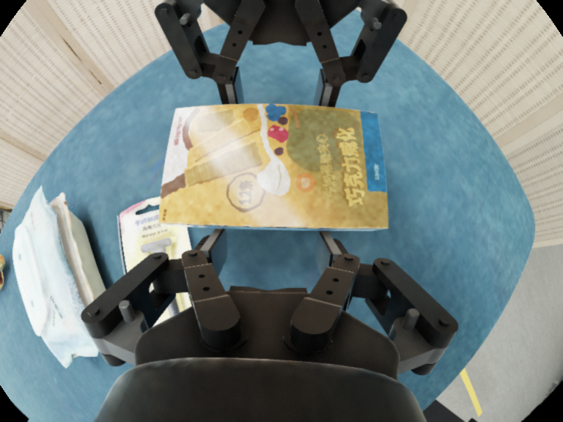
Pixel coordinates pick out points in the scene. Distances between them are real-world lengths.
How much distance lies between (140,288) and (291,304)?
0.062 m

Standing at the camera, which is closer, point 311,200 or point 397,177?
point 311,200

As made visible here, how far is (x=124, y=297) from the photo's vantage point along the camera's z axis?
0.069m

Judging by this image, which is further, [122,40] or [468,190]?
[122,40]

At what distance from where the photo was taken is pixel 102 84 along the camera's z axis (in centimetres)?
57.9

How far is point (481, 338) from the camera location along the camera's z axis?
214 millimetres

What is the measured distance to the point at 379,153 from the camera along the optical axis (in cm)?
14.4

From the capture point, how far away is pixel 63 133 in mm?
627

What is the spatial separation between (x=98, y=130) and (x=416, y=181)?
18.63 inches

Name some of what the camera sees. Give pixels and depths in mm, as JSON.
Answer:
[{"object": "flat yellow-brown box", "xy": [346, 161], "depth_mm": 143}]

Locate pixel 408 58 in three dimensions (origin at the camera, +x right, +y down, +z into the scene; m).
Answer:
(0.235, -0.283, 0.309)

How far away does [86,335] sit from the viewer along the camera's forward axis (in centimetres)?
14.3

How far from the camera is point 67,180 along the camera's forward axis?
246 millimetres

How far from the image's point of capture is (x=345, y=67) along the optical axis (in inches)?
4.86

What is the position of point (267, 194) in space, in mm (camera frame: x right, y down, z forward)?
(-9, -10, 139)

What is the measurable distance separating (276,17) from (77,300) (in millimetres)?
283

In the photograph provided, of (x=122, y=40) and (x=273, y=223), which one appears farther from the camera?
(x=122, y=40)

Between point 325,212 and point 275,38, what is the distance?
0.108m
